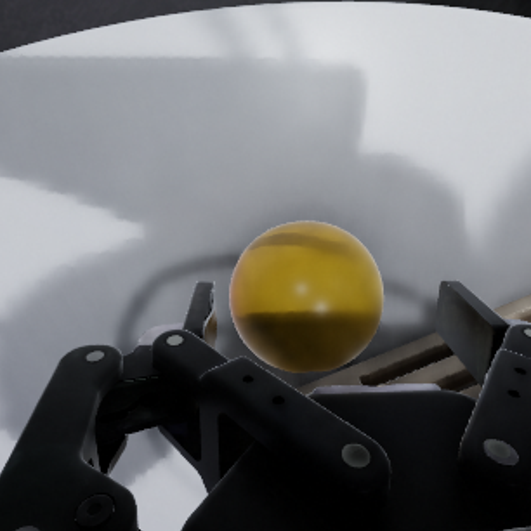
(1) How wide is the yellow toy fruit near x=308, y=323 from the gripper's point of view? Round it. Answer in a sentence.
Solution: The real-world width of the yellow toy fruit near x=308, y=323 is close to 6 cm.
(2) Find the depth of the yellow toy fruit near x=308, y=323. Round it. Answer in a sentence.
Solution: From where the picture was taken, the yellow toy fruit near x=308, y=323 is about 14 cm away.
